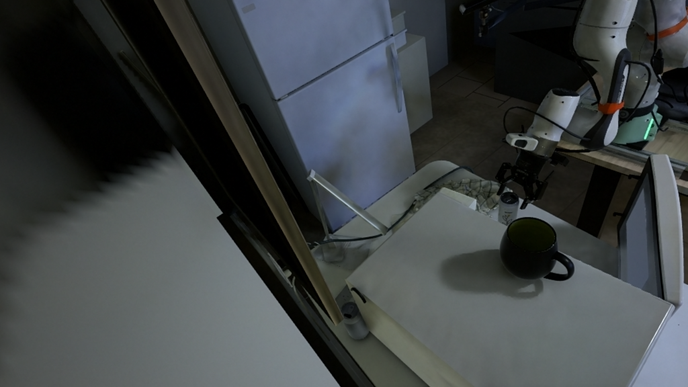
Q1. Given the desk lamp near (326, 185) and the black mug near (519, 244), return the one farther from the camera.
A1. the desk lamp

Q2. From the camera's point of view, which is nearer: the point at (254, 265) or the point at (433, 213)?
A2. the point at (433, 213)

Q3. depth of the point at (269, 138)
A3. 2.227 m

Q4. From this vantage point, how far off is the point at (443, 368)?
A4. 0.707 m

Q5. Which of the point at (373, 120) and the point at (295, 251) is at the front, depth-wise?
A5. the point at (295, 251)

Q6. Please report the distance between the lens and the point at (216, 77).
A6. 0.299 m

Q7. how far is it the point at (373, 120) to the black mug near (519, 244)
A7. 1.367 m

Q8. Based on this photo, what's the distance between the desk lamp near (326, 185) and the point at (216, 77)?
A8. 0.774 m

